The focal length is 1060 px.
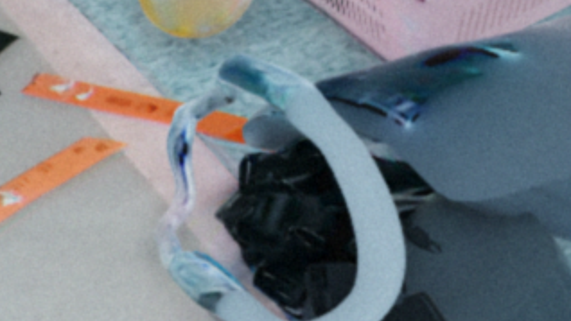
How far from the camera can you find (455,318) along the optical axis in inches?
16.10

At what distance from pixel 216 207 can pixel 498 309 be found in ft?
0.559

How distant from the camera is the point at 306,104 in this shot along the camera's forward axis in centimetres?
44.3

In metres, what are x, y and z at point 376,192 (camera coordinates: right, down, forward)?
(0.035, 0.013, 0.411)

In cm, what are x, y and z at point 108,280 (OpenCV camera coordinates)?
(-8.1, 5.6, 49.2)

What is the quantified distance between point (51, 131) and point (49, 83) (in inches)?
1.61

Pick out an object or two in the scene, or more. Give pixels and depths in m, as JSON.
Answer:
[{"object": "long orange strip", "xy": [65, 88], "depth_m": 0.602}]

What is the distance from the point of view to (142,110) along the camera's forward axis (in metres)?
0.585

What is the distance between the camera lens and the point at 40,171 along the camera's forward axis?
550mm

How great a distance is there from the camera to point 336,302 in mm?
431

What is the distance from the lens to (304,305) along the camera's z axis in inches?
17.50

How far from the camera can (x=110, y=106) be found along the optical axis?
0.589 m

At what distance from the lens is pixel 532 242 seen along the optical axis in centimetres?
43.6
